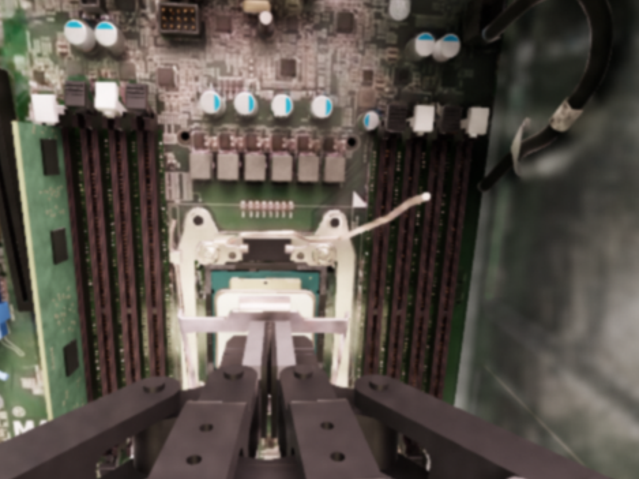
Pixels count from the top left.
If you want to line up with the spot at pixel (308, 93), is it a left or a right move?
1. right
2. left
1
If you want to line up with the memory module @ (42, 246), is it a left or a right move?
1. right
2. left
2
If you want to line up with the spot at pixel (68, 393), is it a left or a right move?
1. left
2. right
1
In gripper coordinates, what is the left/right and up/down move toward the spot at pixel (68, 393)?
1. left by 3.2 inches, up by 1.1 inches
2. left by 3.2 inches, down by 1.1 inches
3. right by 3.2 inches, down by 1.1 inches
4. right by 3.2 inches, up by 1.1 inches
2
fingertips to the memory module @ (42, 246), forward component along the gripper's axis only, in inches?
0.8 inches.
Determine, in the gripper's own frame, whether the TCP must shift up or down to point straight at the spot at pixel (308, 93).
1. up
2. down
1
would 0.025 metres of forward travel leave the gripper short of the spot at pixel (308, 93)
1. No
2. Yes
2
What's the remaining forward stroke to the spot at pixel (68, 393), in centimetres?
2.8 centimetres.
